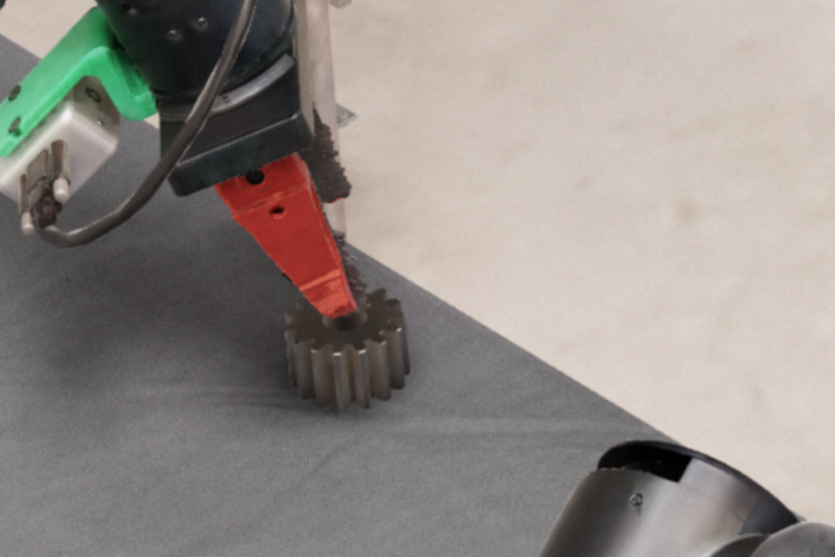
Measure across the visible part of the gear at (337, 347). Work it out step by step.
Physical span ≈ 4.3 cm
Edges: (287, 353), (407, 341)
Span in pixels = sqrt((407 - 287)^2 + (353 - 341)^2) = 121 px
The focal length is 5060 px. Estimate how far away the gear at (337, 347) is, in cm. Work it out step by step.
Distance = focal length * physical span / span in pixels = 5060 * 4.3 / 121 = 179.8 cm
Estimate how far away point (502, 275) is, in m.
3.337
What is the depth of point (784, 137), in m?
3.435
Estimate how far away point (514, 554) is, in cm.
170.0
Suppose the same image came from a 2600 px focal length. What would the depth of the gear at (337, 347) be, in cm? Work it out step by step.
Distance = focal length * physical span / span in pixels = 2600 * 4.3 / 121 = 92.4 cm
